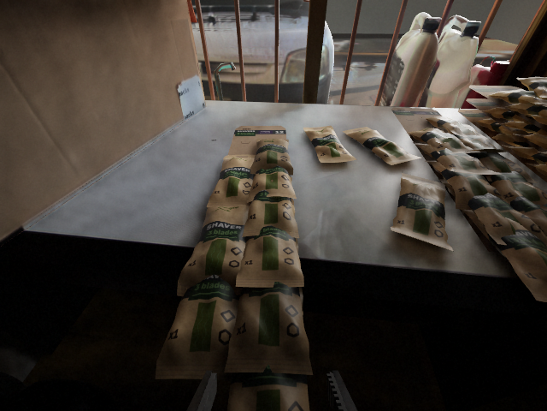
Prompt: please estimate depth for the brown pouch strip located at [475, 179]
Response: about 33.7 cm

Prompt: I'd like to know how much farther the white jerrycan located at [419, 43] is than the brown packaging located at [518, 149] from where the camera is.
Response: about 16.6 cm

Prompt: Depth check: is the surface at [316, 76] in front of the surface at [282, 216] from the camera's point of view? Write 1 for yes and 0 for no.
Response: 0

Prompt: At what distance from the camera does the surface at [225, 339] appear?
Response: about 19.4 cm

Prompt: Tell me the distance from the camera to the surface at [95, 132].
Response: about 37.2 cm

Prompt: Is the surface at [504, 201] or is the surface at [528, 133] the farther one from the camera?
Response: the surface at [528, 133]

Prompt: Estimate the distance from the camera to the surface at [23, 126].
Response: about 28.8 cm

